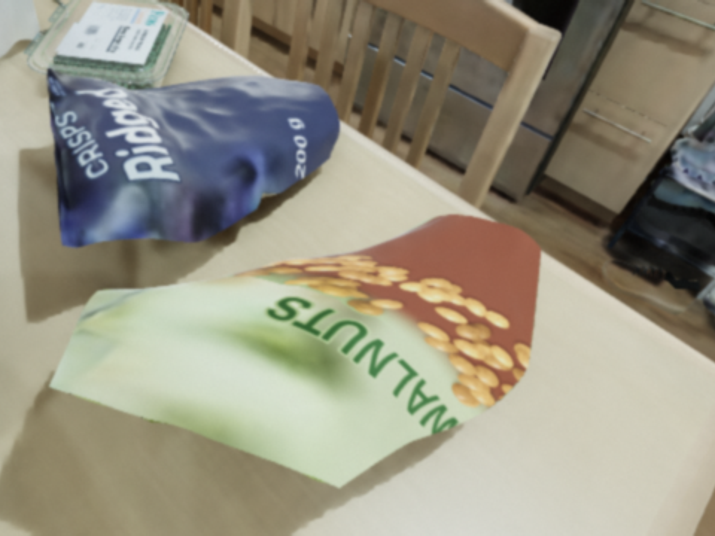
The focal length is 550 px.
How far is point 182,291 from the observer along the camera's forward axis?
1.029 ft

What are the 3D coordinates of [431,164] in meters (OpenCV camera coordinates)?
(0.245, -0.347, 1.875)

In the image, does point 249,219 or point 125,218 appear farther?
point 249,219

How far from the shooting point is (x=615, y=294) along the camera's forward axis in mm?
1608

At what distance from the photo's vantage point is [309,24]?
794 mm

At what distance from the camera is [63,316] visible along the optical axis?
407 mm

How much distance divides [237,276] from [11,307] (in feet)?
0.65

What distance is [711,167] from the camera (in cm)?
149.9

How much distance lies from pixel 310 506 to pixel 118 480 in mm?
123

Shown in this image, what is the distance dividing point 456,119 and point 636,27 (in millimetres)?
525

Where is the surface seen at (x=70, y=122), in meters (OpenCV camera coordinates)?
(-0.223, -0.113, 0.414)

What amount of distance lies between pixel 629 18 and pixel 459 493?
142.1 centimetres

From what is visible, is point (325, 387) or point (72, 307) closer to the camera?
point (325, 387)

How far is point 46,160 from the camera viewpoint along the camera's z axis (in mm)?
516

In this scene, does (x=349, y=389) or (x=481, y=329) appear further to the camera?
(x=481, y=329)

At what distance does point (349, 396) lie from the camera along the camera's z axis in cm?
27.3

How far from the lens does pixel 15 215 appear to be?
464 millimetres
